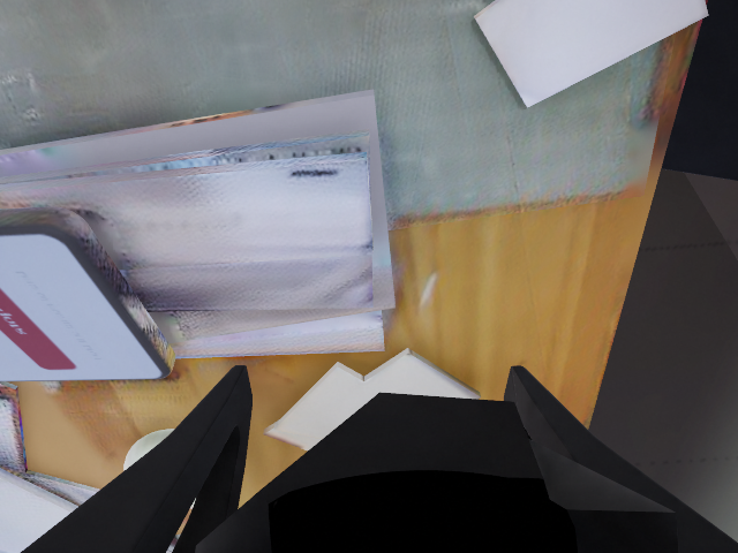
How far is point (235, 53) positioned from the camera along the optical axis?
13.7 centimetres

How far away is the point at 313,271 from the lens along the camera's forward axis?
0.522ft

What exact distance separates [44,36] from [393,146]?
0.095 m

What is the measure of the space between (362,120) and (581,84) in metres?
0.061

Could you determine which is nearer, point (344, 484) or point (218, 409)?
point (344, 484)

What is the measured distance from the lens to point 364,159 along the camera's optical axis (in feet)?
0.429

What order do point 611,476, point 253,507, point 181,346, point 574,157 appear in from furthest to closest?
point 181,346
point 574,157
point 611,476
point 253,507

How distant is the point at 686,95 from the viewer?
0.621 meters

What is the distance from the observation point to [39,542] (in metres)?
0.076

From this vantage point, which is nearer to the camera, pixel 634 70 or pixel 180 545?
pixel 180 545

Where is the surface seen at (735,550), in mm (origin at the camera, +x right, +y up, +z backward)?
(52, -39, -75)

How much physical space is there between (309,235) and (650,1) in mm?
104

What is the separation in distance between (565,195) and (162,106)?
0.403 ft

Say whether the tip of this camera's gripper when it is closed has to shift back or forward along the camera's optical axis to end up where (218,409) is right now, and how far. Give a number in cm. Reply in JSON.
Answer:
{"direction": "back", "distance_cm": 2.6}

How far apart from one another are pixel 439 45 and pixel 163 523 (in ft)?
0.409

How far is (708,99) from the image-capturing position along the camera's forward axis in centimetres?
62.5

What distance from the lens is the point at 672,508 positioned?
0.273ft

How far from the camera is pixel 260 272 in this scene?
15.9 cm

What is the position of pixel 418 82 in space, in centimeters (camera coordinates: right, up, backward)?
(1.3, 5.3, -14.3)

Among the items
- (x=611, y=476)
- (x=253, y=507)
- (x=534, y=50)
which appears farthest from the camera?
(x=534, y=50)

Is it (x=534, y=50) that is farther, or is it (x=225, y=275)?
(x=225, y=275)

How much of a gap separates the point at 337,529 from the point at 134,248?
0.142 m

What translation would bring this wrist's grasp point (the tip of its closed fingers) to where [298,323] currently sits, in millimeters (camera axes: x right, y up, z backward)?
(-27, 11, -43)

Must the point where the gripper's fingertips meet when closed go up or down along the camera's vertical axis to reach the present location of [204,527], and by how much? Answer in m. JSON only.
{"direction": "down", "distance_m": 0.028}

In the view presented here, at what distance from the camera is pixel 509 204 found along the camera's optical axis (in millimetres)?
166

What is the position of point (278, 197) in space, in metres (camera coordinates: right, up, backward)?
(-0.024, 0.021, -0.138)

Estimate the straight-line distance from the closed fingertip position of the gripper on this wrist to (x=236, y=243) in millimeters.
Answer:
55
